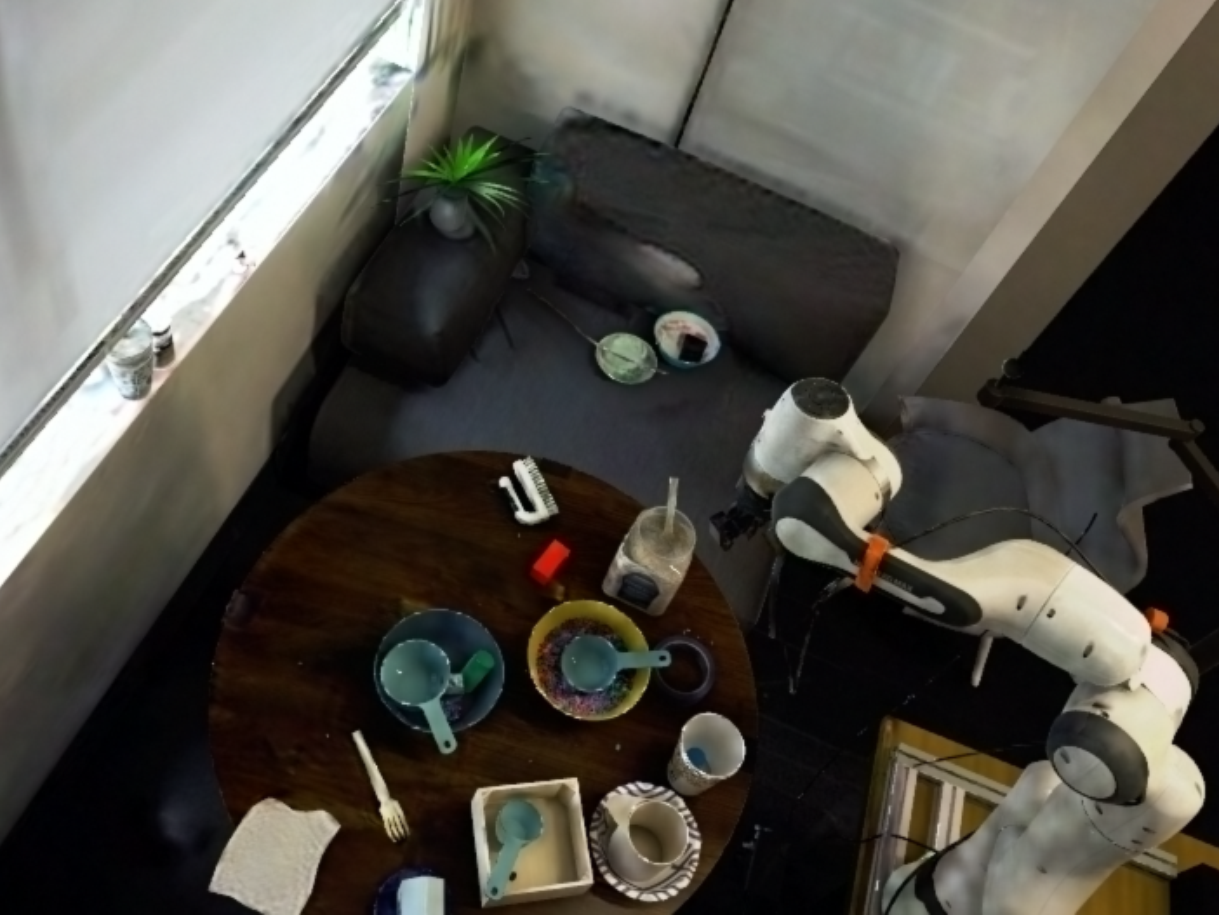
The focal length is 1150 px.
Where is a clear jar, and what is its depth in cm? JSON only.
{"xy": [635, 562], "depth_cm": 163.5}
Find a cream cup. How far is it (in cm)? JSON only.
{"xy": [665, 834], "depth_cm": 151.3}
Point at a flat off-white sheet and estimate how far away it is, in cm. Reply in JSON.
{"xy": [284, 863], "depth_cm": 140.8}
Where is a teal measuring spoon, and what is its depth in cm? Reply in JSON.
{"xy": [524, 818], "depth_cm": 150.1}
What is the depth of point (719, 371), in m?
3.000
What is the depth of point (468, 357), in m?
2.826
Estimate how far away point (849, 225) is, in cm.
281.7
